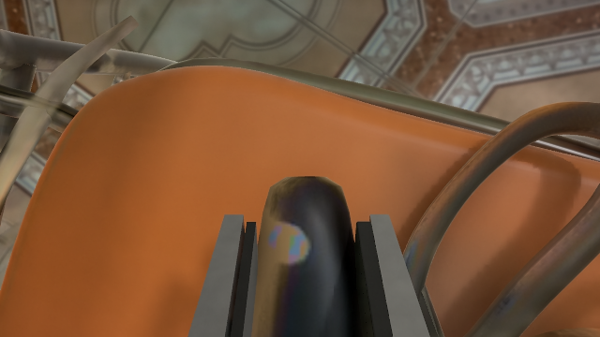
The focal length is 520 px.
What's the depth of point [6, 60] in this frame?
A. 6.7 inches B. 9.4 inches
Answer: B
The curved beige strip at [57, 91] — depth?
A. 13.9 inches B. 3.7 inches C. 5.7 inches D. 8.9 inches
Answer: D
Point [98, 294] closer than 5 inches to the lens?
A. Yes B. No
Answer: B
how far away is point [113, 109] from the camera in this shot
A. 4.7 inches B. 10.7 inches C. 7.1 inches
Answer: C
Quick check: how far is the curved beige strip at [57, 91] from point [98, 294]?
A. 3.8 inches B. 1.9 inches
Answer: A
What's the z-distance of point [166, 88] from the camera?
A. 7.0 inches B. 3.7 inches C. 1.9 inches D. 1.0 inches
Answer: A
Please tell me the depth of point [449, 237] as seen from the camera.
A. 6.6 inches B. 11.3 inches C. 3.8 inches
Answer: A
